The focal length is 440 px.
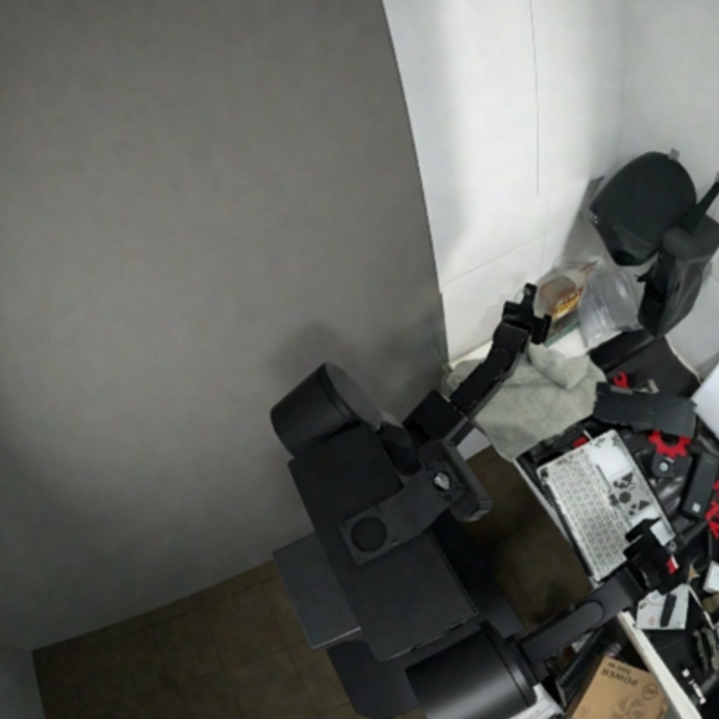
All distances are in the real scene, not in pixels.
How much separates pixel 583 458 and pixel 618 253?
47.8 centimetres

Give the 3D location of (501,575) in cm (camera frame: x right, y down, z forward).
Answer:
(53.7, 81.7, 145.8)

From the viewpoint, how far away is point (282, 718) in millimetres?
1283

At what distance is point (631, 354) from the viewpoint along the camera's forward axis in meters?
1.044

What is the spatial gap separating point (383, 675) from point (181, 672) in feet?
3.170

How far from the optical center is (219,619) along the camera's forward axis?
1.577 metres

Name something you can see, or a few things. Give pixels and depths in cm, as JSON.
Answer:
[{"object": "black hanging backpack", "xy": [649, 185], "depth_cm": 72.7}, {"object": "black hanging bag", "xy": [656, 314], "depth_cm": 84.2}, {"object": "black battery", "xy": [703, 492], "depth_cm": 78.0}]

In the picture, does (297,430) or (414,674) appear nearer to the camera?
(414,674)

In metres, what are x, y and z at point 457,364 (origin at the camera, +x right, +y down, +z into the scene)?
(0.266, 0.014, 1.174)

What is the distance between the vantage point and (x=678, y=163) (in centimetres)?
71.6

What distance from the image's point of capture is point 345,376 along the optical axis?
24.94 inches

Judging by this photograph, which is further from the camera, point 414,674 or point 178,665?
point 178,665

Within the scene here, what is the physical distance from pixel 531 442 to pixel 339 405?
0.639 m

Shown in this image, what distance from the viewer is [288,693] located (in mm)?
1345

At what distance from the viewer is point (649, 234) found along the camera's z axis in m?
0.733

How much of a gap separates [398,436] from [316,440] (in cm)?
20.2

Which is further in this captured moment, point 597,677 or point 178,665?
point 178,665

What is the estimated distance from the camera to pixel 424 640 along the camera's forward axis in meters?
0.366
